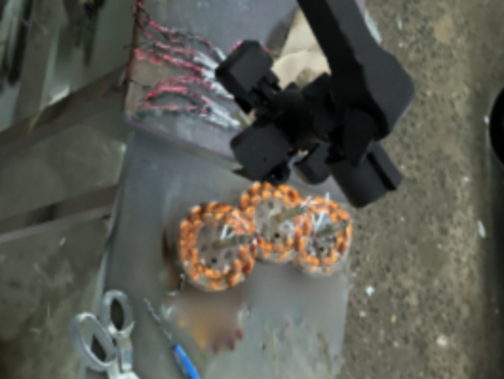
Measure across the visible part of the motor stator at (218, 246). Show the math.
Physical size: about 12.3 cm
Edges: (213, 291), (223, 202)
Apparent size = sqrt((223 - 213)^2 + (291 - 202)^2) = 90 px
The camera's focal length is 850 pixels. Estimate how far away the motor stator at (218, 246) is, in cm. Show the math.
Distance = focal length * physical size / apparent size = 850 * 12.3 / 90 = 116.2 cm
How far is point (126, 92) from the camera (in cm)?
115.2
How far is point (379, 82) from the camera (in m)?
0.81
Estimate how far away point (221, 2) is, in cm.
127.6
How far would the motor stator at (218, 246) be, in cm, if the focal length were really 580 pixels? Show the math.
Distance = focal length * physical size / apparent size = 580 * 12.3 / 90 = 79.3 cm
